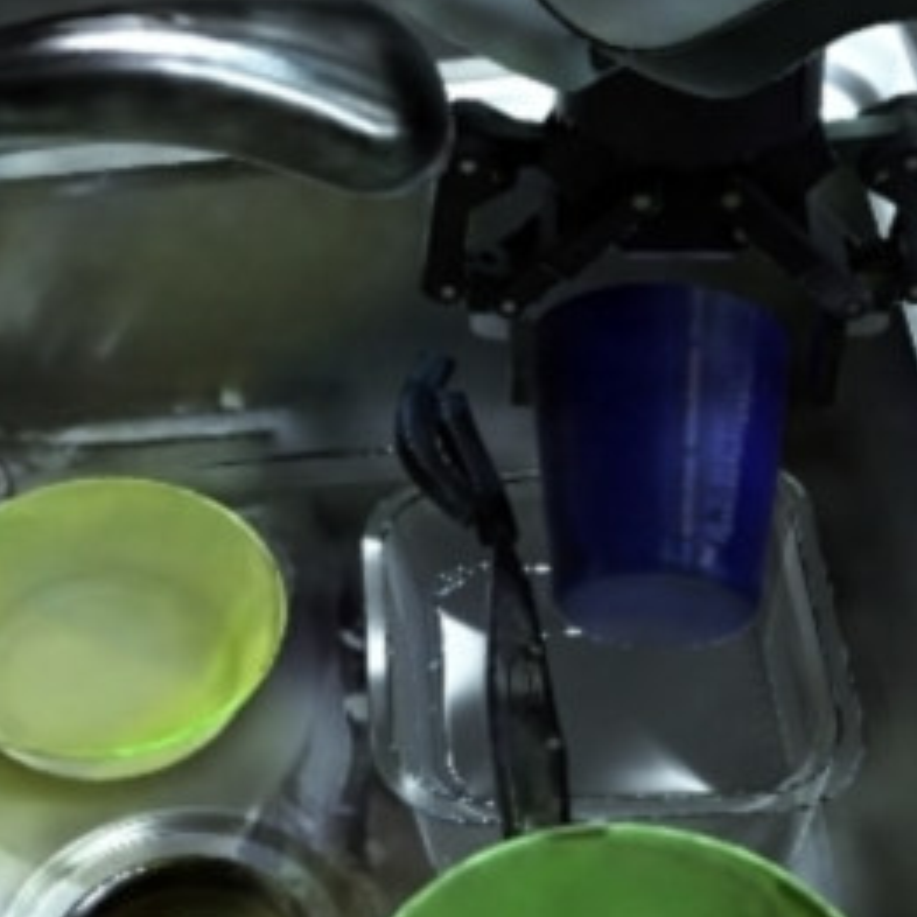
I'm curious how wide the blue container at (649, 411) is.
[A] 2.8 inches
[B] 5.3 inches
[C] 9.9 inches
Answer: A
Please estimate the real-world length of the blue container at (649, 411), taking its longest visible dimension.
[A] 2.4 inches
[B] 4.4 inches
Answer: B
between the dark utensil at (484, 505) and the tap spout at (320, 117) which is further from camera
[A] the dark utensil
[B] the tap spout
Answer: A
